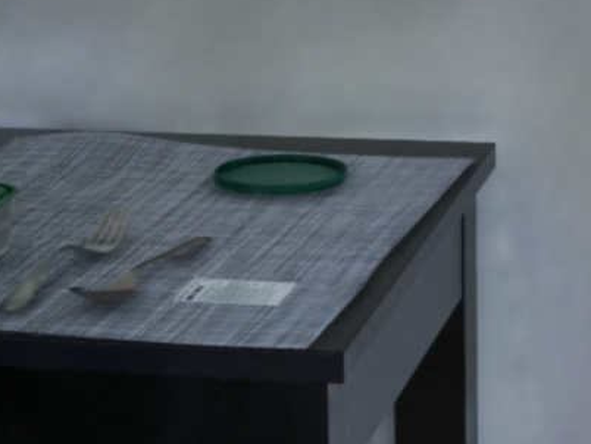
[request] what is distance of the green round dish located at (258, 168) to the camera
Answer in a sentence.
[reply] The range from the camera to the green round dish located at (258, 168) is 1.97 metres.
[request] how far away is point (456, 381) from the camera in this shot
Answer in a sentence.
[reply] Looking through the camera, point (456, 381) is about 2.03 metres away.
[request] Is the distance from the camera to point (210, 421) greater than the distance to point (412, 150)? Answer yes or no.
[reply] no
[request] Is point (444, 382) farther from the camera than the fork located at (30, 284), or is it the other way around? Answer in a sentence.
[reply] Of point (444, 382) and the fork located at (30, 284), the one farther from the camera is point (444, 382).
